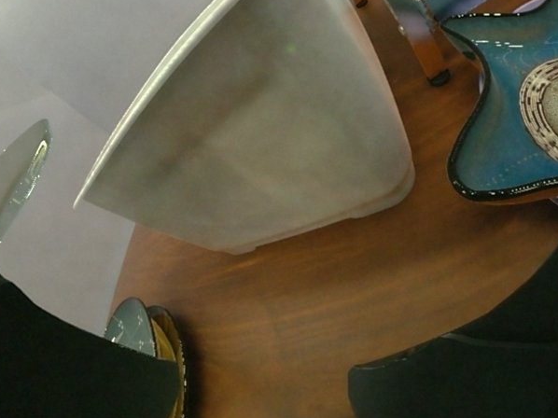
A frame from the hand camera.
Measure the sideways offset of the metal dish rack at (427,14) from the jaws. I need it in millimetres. Something like 121 mm right.
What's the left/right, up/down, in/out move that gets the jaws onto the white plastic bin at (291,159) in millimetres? It needs 14 mm right, 66 mm up and 72 mm forward.
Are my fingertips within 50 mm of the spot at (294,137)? No
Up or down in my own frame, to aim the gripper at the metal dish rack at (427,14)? In the end effector's frame, the vertical direction toward the metal dish rack at (427,14) is up.
